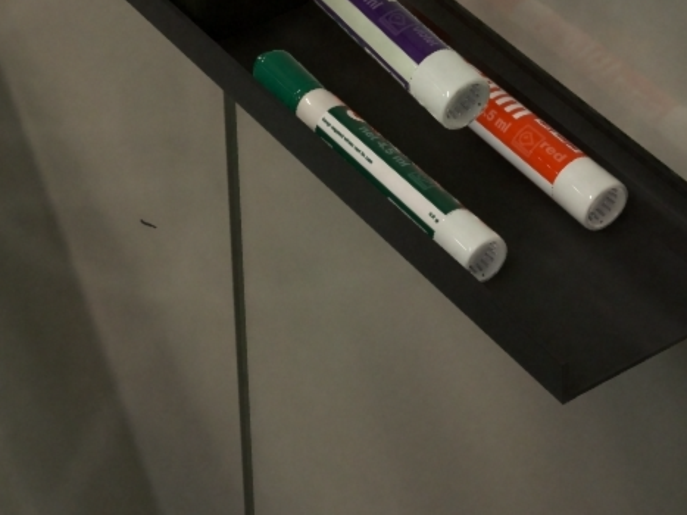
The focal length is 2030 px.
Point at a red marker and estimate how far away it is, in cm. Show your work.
Location: (531, 141)
Edge pixels: (511, 163), (544, 121)
Span in the image = √((544 − 511)² + (163 − 121)²) = 53 px
Actual span ≈ 1.7 cm
Depth = focal length × actual span ÷ span in the image = 2030 × 1.7 ÷ 53 = 65.1 cm
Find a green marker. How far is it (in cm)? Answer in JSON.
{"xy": [455, 222], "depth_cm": 62.2}
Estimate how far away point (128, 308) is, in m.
1.13
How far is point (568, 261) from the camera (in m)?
0.64
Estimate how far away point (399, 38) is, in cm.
60.5
